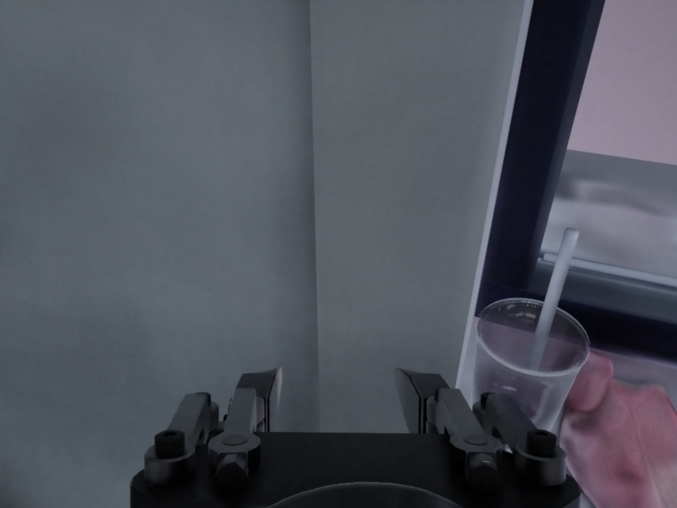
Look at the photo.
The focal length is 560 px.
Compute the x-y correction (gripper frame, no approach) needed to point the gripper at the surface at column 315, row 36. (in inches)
Left: 0.4 inches, up: 5.7 inches.
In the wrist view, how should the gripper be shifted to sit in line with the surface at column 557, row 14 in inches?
Right: 7.3 inches, up: 8.9 inches.
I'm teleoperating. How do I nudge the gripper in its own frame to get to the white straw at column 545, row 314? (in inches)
Right: 7.4 inches, down: 0.9 inches, forward: 9.6 inches.
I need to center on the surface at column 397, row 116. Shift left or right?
Right.
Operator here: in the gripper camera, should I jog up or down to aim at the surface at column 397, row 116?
Up.
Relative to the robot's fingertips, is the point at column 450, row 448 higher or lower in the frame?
Lower.
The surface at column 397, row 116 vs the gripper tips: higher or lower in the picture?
Higher.
